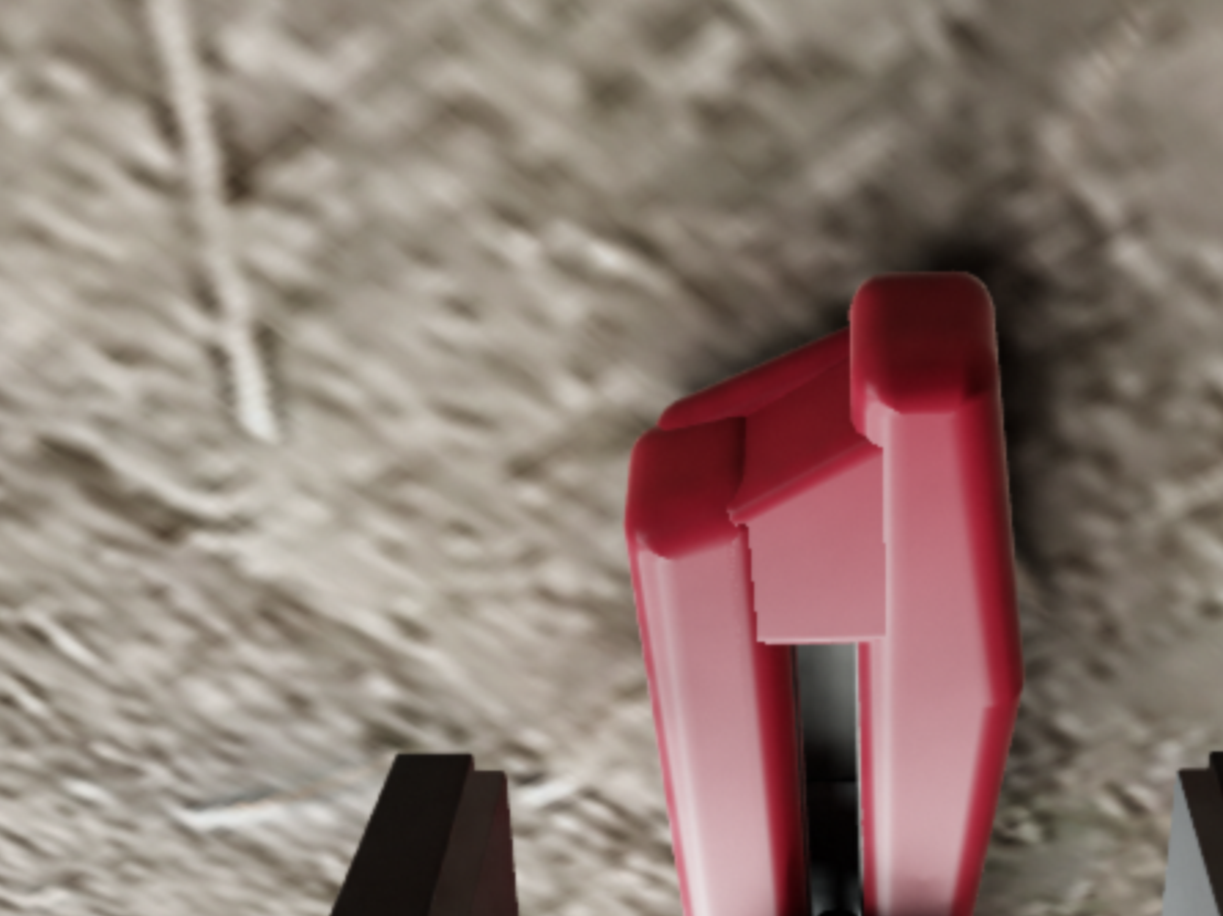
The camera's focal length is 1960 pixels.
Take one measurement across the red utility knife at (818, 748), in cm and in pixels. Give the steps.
Real size ≈ 3.2 cm
Edges: (661, 762), (1011, 732)
Size in pixels = √((1011 − 661)² + (762 − 732)²) = 351 px
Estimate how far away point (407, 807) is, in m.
0.161
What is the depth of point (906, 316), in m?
0.149
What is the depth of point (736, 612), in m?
0.164
